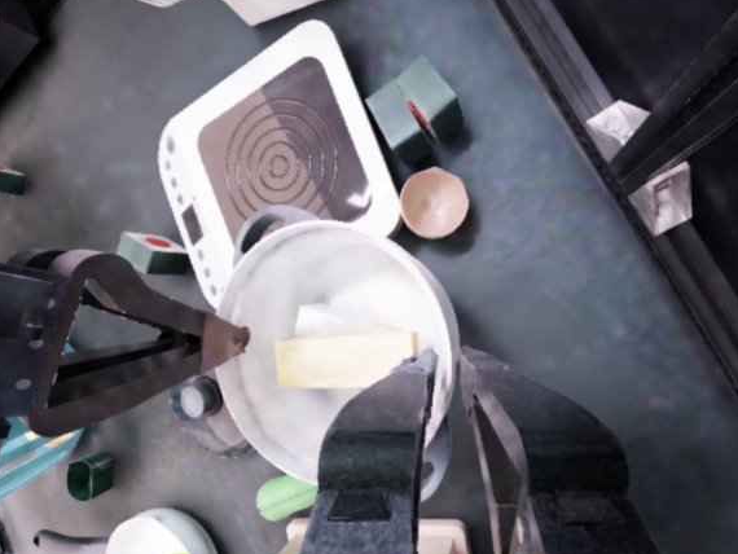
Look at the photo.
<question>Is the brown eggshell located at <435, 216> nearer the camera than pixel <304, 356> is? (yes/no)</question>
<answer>No</answer>
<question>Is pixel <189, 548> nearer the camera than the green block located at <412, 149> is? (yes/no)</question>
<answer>No</answer>
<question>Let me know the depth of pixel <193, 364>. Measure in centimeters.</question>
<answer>Roughly 14.7 centimeters</answer>
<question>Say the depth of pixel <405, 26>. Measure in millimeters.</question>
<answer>Roughly 253 millimeters</answer>
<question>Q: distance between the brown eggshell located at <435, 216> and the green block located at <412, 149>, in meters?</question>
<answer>Roughly 0.046 meters</answer>
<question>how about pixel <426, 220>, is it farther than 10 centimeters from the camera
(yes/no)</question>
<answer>Yes</answer>
